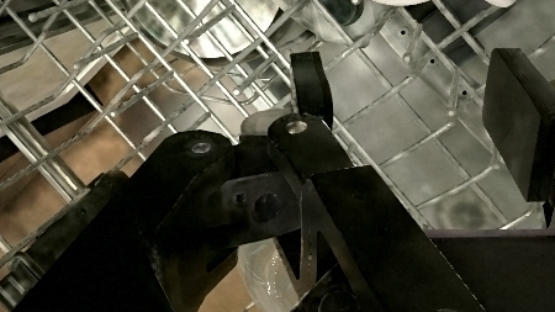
From the lens, the point at x=550, y=223 is about 0.13 m away.
Of the point at x=472, y=35 and the point at x=9, y=209, the more remote from the camera is the point at x=9, y=209.
The segment joining the point at x=9, y=209 and the point at x=204, y=5 has a length of 0.98 m.
